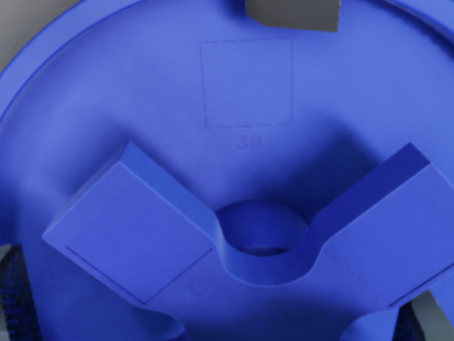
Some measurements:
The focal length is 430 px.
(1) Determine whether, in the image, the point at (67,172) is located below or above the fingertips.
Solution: In the image, the point at (67,172) is above the fingertips.
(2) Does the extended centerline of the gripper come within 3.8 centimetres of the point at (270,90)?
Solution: no
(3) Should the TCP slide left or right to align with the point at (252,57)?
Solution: Right for the point at (252,57).
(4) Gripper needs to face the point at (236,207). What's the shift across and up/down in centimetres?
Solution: Shift 0.7 centimetres to the right and 1.8 centimetres up.
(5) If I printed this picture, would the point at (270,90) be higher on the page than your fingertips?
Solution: Yes.
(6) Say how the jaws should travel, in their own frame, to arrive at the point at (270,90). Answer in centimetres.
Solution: In the end effector's own frame, reaching the point at (270,90) takes a move of 1.7 centimetres to the right, 5.7 centimetres up and 1.5 centimetres forward.
